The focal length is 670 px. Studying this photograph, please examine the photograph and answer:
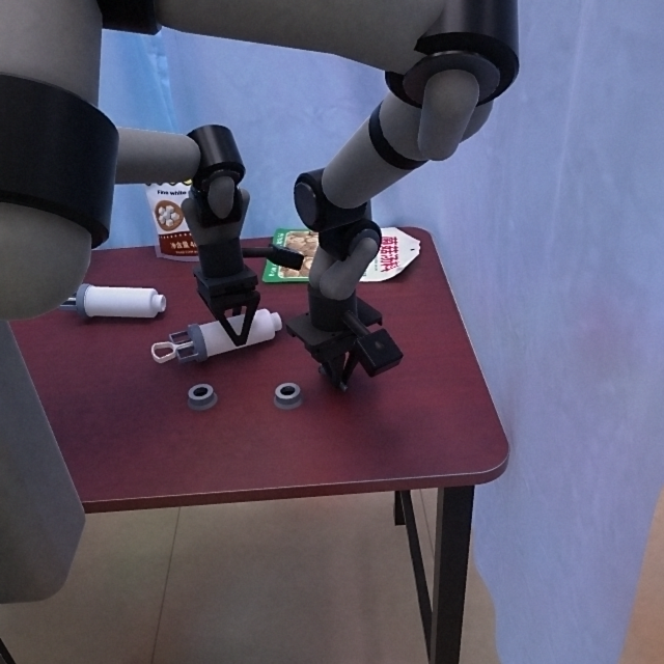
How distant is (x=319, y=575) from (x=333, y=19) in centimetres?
131.1

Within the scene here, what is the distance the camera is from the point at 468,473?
72.5cm

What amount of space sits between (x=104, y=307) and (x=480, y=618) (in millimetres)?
976

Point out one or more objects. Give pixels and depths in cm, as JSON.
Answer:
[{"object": "white syringe barrel", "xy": [218, 343], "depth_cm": 90.3}, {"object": "gray ring coupler", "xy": [296, 400], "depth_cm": 82.9}]

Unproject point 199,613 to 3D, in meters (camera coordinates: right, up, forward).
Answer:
(-0.281, -0.599, 1.427)

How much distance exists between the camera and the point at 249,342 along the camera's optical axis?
0.926 meters

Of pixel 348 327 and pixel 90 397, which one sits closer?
pixel 348 327

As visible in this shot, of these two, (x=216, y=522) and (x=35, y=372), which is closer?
(x=35, y=372)

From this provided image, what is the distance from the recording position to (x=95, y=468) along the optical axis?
0.765 metres

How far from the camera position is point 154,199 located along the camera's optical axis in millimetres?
1117

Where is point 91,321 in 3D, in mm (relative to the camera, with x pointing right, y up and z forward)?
(-366, 17, 1023)

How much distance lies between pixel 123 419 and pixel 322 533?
865mm

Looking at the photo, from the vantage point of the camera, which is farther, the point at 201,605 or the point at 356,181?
the point at 201,605

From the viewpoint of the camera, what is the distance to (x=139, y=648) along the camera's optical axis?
4.494ft

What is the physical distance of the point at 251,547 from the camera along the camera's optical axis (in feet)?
5.117

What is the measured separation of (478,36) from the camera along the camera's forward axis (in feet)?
1.333

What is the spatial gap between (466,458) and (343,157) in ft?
1.160

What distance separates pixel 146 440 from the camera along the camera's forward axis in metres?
0.798
